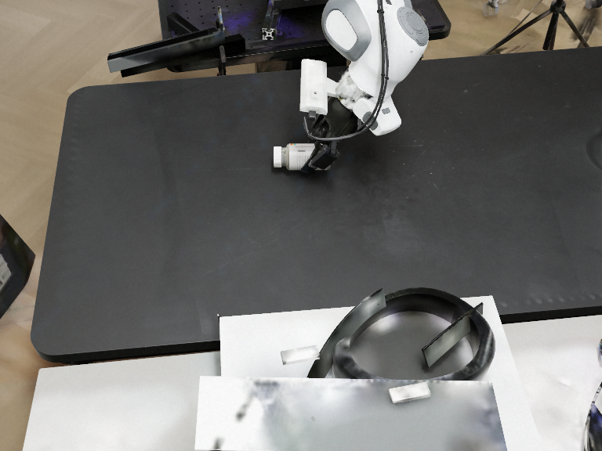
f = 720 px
(1) Looking at this photo, what's the depth of the spot at pixel (288, 438)? Reply in plain English.
Solution: That's 78.8 cm.
(2) Find the depth of the spot at pixel (54, 414). Reply in plain English.
Solution: About 108.6 cm from the camera.
(3) What's the range from the camera to the white pill bottle at (297, 156)? Reply in plain English.
Solution: The depth is 134.9 cm.
(4) Out of the spot at pixel (54, 409) and the spot at pixel (131, 90), which is closer in? Reply in plain English.
Solution: The spot at pixel (54, 409), by the look of it.
(5) Say the depth of the spot at pixel (125, 418). Reply in plain English.
Solution: Maybe 108.2 cm.
(6) How much farther from the camera is the spot at pixel (103, 142) than the spot at pixel (328, 361)? Reply in plain English.
Solution: It's 46.2 cm farther away.
(7) how far is it the white pill bottle at (297, 156) to the spot at pixel (54, 409)
Reply in plain English.
Solution: Straight line: 61.3 cm.
